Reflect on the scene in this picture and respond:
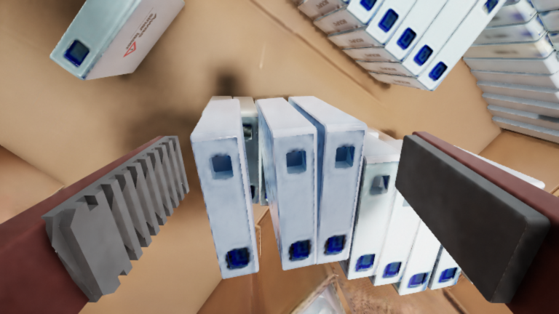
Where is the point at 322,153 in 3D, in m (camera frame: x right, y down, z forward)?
(0.021, -0.002, 0.112)

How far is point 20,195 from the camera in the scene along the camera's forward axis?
0.22m

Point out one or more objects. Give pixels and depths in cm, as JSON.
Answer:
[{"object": "white box", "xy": [231, 209], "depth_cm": 11.3}]

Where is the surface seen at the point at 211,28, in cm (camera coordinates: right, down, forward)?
(-6.7, -12.6, 23.0)

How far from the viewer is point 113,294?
33.9 centimetres

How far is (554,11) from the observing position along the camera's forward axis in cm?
17.8

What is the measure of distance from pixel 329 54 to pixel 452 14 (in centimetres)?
11.1

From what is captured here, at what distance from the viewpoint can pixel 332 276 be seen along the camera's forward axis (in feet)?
0.60

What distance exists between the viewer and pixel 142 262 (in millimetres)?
326

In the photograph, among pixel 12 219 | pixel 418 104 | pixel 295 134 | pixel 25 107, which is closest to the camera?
pixel 12 219

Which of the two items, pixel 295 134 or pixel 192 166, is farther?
pixel 192 166

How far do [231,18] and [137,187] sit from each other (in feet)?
0.74

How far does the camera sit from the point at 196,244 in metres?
0.33

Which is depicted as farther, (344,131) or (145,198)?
(344,131)

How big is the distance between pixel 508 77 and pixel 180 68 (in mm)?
352

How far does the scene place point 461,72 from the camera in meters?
0.29

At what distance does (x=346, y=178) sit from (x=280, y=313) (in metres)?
0.16

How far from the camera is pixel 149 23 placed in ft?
0.59
